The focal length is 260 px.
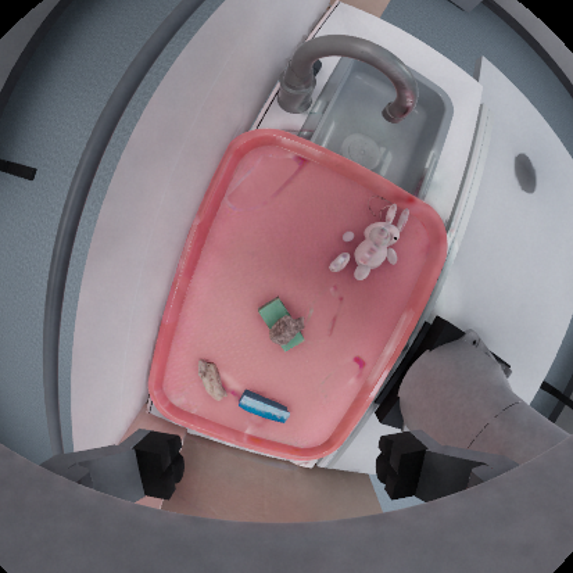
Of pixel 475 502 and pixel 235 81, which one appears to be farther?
pixel 235 81

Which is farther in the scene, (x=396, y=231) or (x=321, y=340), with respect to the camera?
(x=321, y=340)

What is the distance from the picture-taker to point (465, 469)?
46 mm

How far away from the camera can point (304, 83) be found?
221 mm

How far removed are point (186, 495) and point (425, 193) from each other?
51.0 cm

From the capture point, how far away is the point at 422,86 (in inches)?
11.10

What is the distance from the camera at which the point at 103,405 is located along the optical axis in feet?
0.620

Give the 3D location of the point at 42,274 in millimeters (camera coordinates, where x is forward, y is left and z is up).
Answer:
(980, 1291, 92)

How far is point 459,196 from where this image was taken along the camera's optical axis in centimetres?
30.3

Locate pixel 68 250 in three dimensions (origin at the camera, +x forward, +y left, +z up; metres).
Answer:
(0.081, 0.088, 0.016)

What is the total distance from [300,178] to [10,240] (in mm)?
1743

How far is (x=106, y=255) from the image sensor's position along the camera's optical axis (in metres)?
0.132

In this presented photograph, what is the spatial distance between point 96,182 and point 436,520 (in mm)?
1371

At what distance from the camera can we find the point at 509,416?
16.7 centimetres

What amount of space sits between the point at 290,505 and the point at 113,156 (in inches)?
53.50

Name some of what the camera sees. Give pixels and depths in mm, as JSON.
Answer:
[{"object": "rock", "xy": [292, 326], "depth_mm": 290}, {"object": "blue block", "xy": [258, 403], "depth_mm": 322}, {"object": "plush bunny", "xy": [375, 257], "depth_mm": 282}]

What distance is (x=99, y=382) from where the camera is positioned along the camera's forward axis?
0.560 ft

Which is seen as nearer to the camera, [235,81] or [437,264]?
[235,81]
